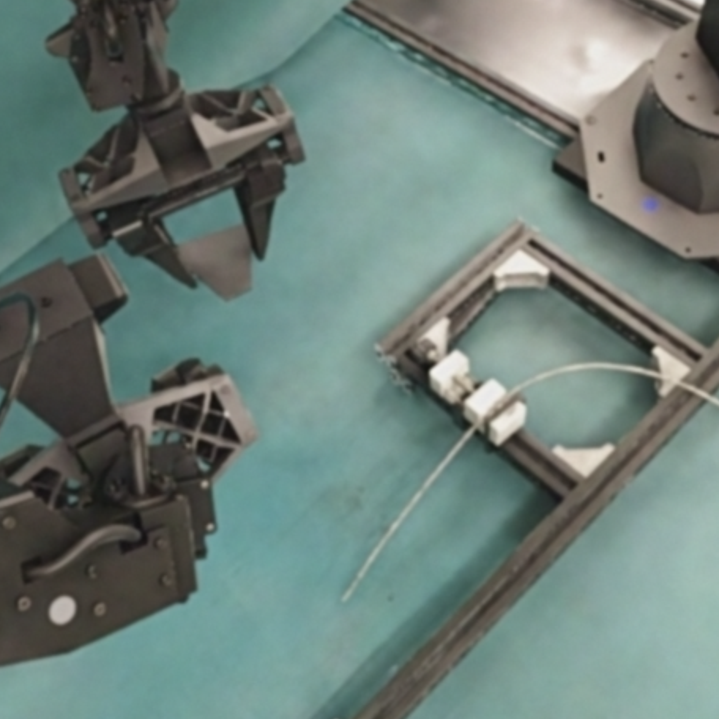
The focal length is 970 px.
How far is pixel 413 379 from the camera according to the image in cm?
69.1

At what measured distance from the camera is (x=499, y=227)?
785 millimetres

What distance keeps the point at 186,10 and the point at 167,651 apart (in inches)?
20.89

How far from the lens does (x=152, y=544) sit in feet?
1.286

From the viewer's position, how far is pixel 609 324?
0.697 m

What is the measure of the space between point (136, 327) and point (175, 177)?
206 millimetres

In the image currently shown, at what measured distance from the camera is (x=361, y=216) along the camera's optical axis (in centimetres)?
80.8

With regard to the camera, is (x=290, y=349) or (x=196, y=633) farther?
(x=290, y=349)

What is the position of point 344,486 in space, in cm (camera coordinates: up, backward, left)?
(-9.0, -68.1, 1.1)

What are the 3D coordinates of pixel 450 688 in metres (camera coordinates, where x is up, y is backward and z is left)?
(-0.207, -0.600, -0.057)

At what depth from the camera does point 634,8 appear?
896 millimetres

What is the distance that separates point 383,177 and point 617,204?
19.7cm

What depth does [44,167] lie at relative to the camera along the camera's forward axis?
0.818 meters

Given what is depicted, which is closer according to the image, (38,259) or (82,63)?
(82,63)

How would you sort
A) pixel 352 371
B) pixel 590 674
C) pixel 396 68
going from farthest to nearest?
pixel 396 68 > pixel 352 371 > pixel 590 674

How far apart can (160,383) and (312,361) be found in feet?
0.694

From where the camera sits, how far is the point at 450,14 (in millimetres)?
924
